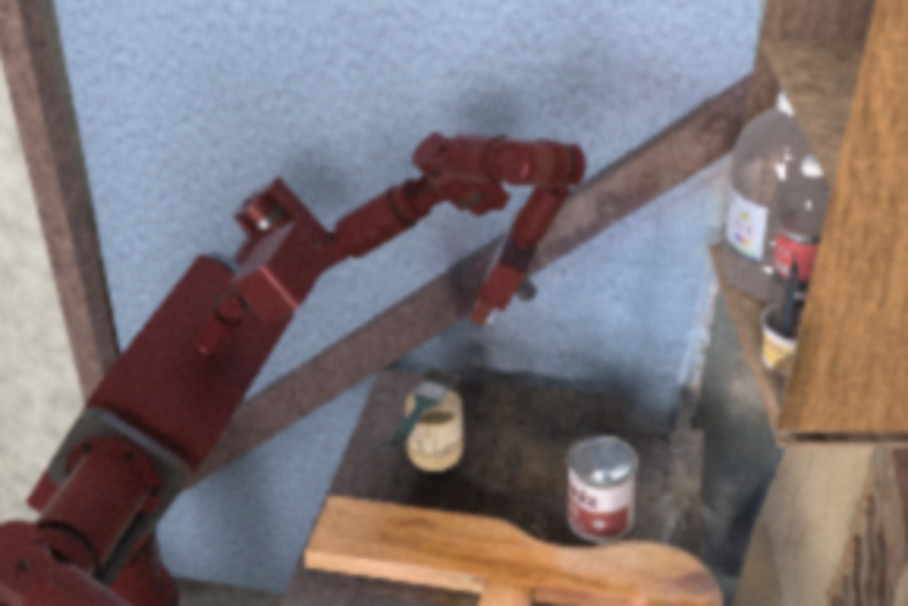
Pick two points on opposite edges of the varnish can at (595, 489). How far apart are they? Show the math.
Actual size ≈ 10.0 cm
Edge pixels: (569, 489), (633, 489)
Apparent size = 633 − 569 = 64 px
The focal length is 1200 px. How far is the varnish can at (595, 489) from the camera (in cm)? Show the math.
Depth = focal length × actual size ÷ apparent size = 1200 × 10.0 ÷ 64 = 187.5 cm
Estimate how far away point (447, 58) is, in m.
2.01
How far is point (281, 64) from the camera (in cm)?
207.9
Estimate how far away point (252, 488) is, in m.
2.61
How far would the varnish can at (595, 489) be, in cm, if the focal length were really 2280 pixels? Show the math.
Depth = focal length × actual size ÷ apparent size = 2280 × 10.0 ÷ 64 = 356.2 cm
